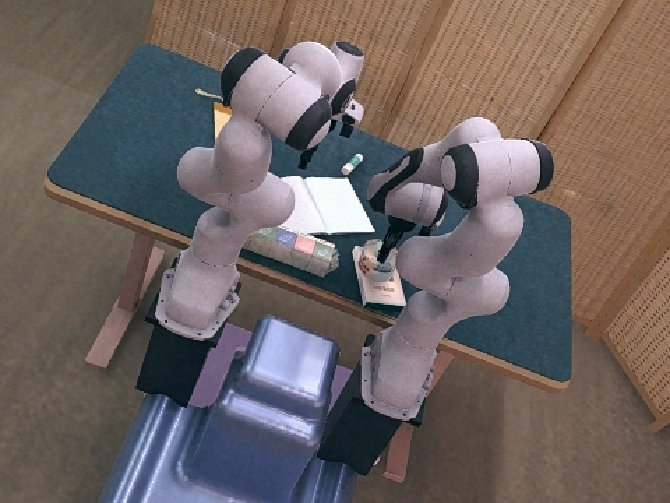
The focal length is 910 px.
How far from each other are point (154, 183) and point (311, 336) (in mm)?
598

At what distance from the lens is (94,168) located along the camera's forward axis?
2321mm

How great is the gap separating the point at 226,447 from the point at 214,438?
0.04 metres

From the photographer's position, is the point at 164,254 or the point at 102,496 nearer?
the point at 102,496

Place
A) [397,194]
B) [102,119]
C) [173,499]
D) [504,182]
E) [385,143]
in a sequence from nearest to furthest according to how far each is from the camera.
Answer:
[504,182] → [397,194] → [173,499] → [102,119] → [385,143]

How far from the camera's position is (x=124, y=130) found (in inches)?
96.74

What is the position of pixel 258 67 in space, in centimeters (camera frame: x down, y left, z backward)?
(-32.3, 13.4, -160.2)

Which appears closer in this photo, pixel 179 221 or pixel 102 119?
pixel 179 221

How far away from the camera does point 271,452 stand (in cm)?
207.5

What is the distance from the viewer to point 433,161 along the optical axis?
185.5 cm

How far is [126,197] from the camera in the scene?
2287 millimetres

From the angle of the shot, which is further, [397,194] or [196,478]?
[196,478]

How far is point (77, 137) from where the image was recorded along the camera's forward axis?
2.38 metres

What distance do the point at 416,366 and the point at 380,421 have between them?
231 millimetres

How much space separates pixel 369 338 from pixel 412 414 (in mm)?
223

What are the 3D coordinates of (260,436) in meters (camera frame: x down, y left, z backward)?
(0.416, 0.168, -2.045)

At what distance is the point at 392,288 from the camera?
234.3 cm

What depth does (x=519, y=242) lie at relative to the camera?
2.69 meters

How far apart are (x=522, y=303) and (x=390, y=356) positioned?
0.60m

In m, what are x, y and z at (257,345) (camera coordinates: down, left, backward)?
(0.214, 0.176, -2.063)

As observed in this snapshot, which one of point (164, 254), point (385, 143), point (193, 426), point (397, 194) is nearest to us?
point (397, 194)

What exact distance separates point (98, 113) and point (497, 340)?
1.23 m

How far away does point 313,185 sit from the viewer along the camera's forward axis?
2.54 metres
